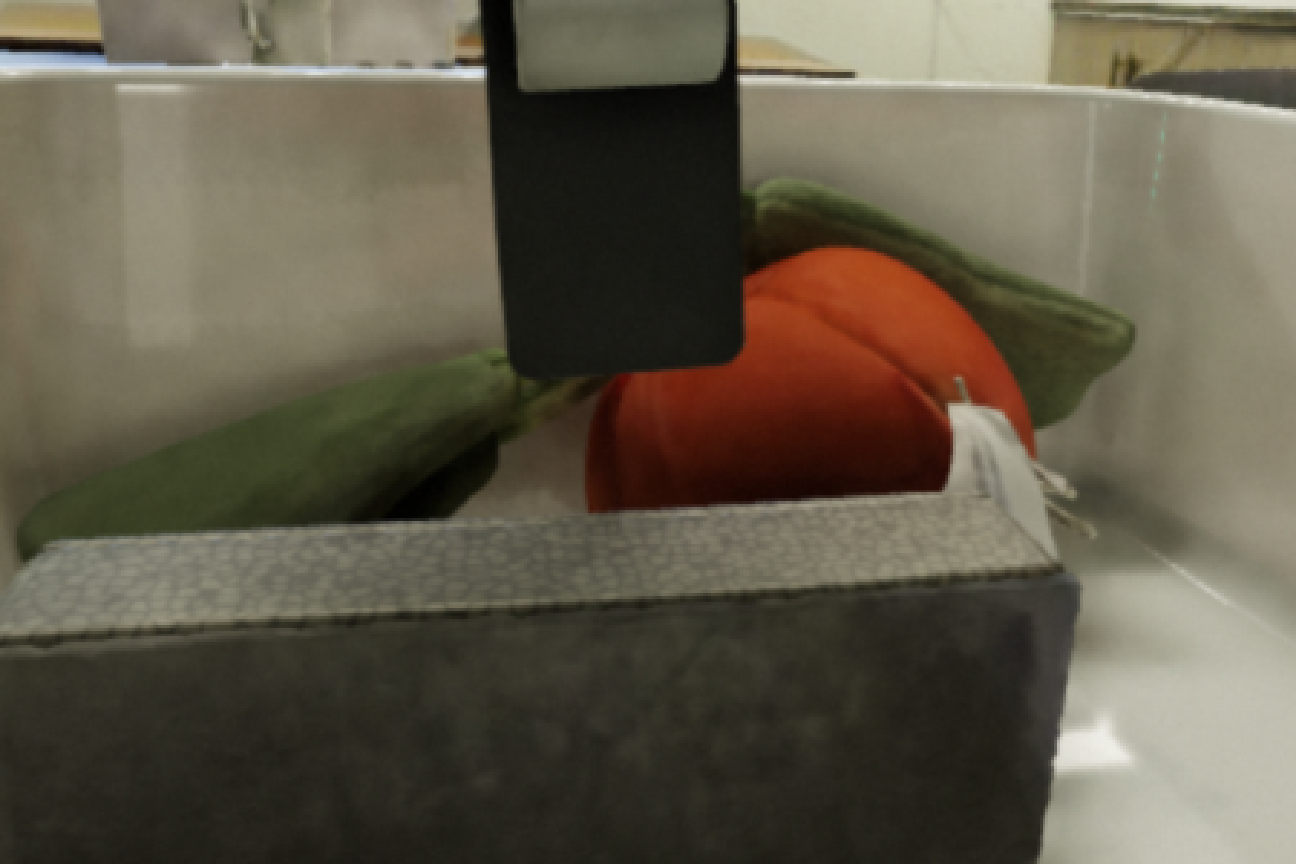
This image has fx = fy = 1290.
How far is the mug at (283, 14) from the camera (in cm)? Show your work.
Physical size: about 8.8 cm
Edges: (239, 14), (331, 14)
Size in pixels = 331 - 239 = 92 px
Depth = focal length * physical size / size in pixels = 1290 * 8.8 / 92 = 123.4 cm
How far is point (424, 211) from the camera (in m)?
0.240
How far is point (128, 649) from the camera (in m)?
0.132
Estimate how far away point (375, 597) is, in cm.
14.2
